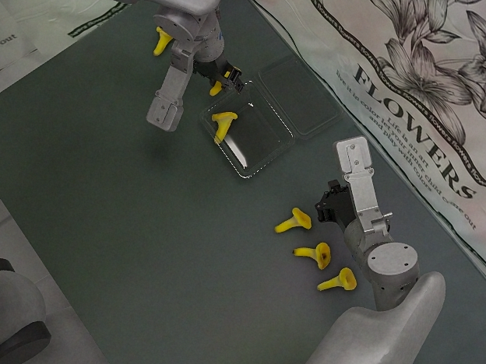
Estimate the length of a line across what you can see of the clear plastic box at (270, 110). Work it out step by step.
Physical size ≈ 23.7 cm
Opposite edges: (217, 146), (321, 77)
Apparent size = √((321 - 217)² + (146 - 77)²) = 125 px
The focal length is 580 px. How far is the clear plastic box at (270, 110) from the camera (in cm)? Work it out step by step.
Depth = focal length · physical size / apparent size = 580 · 23.7 / 125 = 110.0 cm
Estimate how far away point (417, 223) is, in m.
1.053
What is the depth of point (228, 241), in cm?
104.4
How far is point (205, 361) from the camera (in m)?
0.991
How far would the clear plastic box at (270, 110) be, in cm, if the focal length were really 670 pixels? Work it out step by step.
Depth = focal length · physical size / apparent size = 670 · 23.7 / 125 = 127.0 cm
